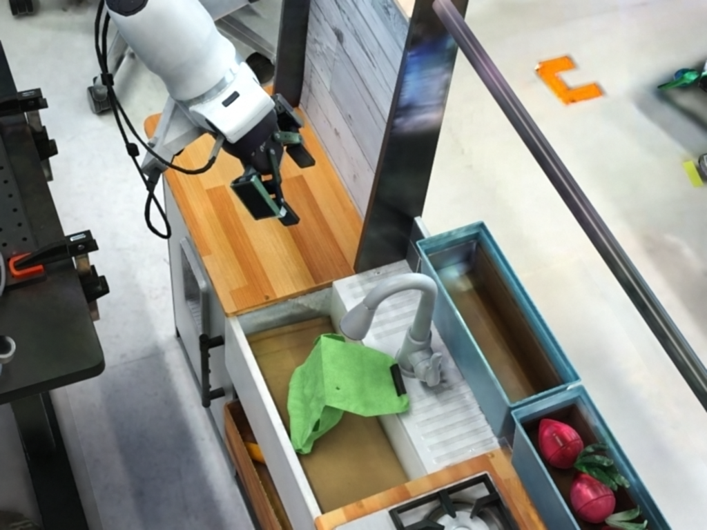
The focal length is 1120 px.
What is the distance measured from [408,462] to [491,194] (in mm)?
1078

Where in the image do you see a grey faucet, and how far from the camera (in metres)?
[351,323], 1.387 metres

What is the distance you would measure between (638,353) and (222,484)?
0.879 metres

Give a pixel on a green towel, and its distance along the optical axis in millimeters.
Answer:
(330, 368), 1489 millimeters

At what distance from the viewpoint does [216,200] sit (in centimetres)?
167.7

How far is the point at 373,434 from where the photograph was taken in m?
1.576

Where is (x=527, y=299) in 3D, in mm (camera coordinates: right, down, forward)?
(220, 43, 1414)

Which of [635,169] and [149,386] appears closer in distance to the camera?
[149,386]

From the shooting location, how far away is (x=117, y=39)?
252.0 cm

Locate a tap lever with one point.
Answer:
[431, 367]

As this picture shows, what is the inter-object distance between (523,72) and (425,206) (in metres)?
0.510

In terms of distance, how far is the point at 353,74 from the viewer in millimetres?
1557

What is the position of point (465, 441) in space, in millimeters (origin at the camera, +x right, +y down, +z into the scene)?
(148, 233, 1474)

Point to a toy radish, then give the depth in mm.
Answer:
(551, 439), 1304 mm

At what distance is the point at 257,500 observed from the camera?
5.636 feet

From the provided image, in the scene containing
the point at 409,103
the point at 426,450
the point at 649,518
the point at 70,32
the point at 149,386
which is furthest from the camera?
the point at 70,32

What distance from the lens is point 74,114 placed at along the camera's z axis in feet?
8.270

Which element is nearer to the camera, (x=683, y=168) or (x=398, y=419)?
(x=398, y=419)

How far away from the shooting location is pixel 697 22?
2890mm

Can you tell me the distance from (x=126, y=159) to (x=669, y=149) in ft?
4.095

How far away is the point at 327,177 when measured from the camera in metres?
1.721
